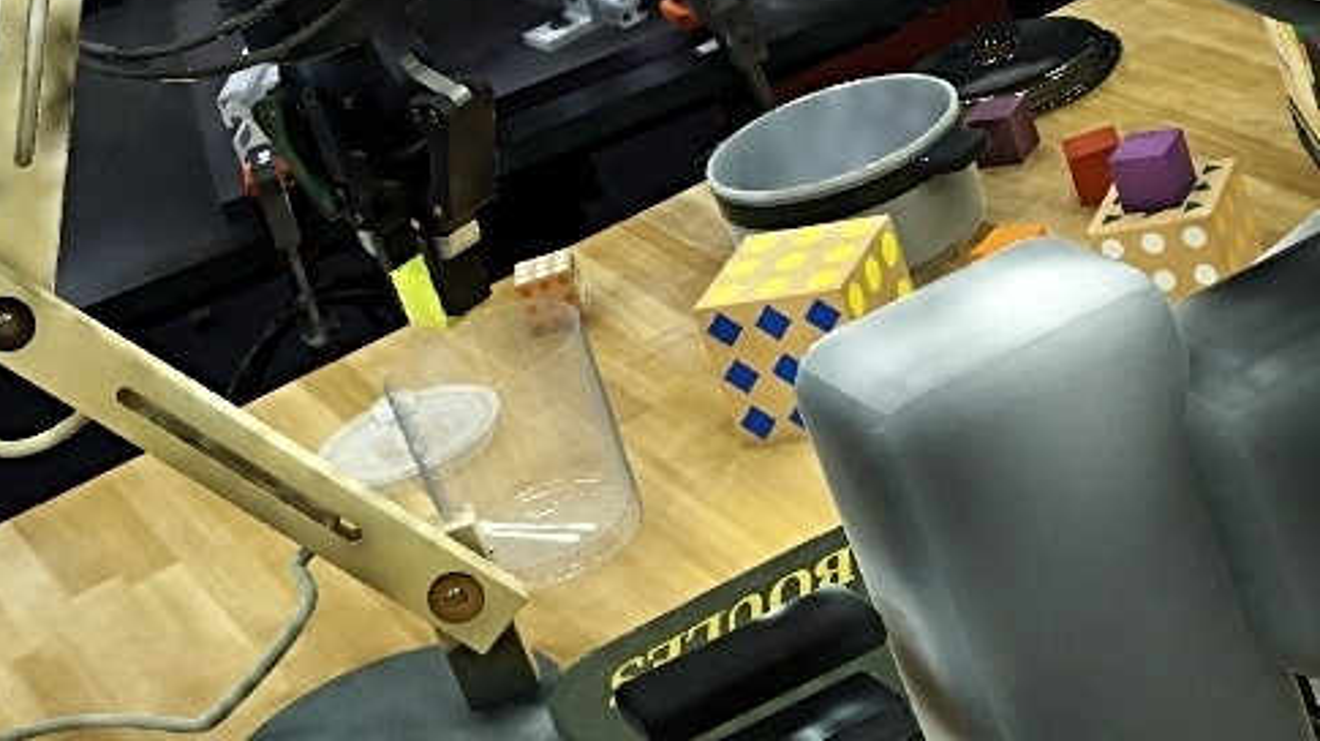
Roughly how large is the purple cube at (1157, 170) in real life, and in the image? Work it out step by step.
Real span ~ 3.4 cm
Edge pixels: (1113, 177), (1191, 165)
Span in the image = sqrt((1191 - 1113)**2 + (177 - 165)**2) = 79 px
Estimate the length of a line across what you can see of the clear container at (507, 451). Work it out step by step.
Real span ~ 8.4 cm
Edge pixels: (424, 485), (611, 410)
Span in the image = sqrt((611 - 424)**2 + (485 - 410)**2) = 201 px
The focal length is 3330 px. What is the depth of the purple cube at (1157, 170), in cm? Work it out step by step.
Distance from the camera = focal length * real span / span in the image = 3330 * 3.4 / 79 = 143.3 cm
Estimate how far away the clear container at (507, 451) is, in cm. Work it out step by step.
Distance from the camera = focal length * real span / span in the image = 3330 * 8.4 / 201 = 139.2 cm
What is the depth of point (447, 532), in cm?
125.9
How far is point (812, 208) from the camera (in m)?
1.529
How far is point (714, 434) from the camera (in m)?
1.469
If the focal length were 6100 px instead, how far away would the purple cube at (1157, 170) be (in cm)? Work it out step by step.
Distance from the camera = focal length * real span / span in the image = 6100 * 3.4 / 79 = 262.5 cm
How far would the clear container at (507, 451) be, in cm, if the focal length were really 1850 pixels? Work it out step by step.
Distance from the camera = focal length * real span / span in the image = 1850 * 8.4 / 201 = 77.3 cm
